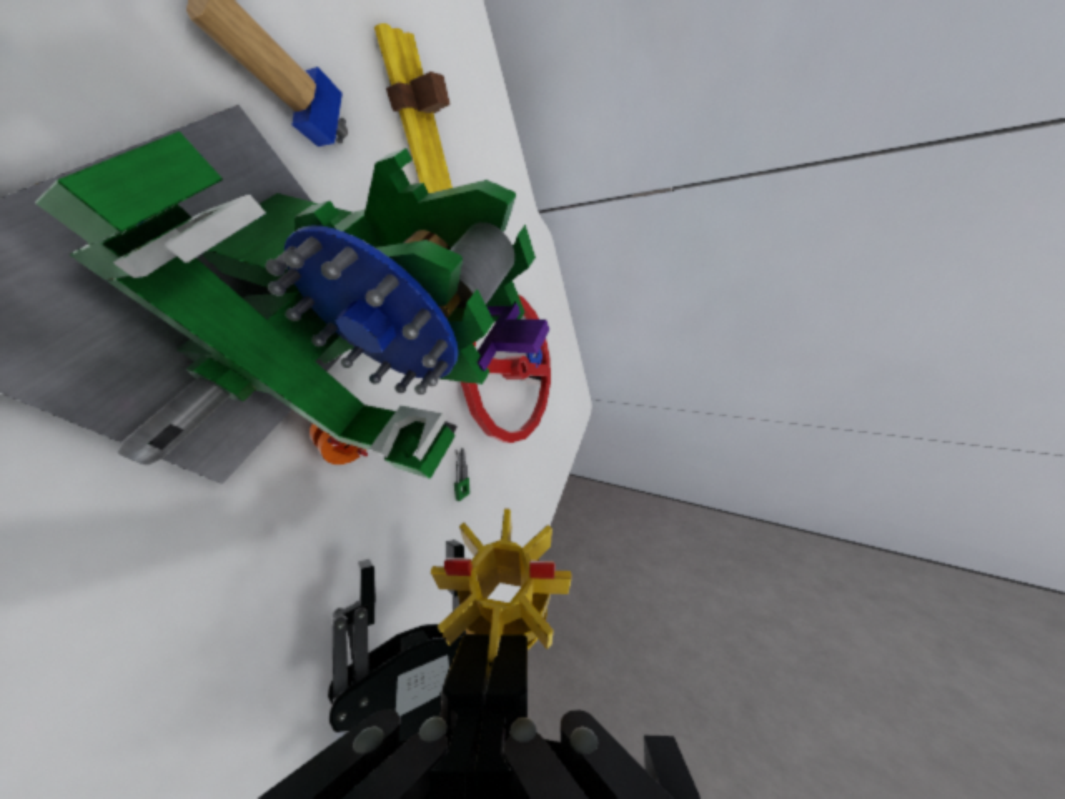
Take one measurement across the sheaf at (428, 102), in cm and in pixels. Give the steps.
Real span ≈ 4.1 cm
Edges: (392, 111), (449, 97)
Span in pixels = sqrt((449 - 392)^2 + (111 - 97)^2) = 59 px
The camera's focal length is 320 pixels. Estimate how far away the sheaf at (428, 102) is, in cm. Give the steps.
Distance = focal length * real span / span in pixels = 320 * 4.1 / 59 = 22.2 cm
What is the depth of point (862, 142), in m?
0.287
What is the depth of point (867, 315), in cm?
38.8
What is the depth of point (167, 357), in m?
0.138
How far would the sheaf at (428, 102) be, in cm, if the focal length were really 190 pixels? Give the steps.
Distance = focal length * real span / span in pixels = 190 * 4.1 / 59 = 13.2 cm
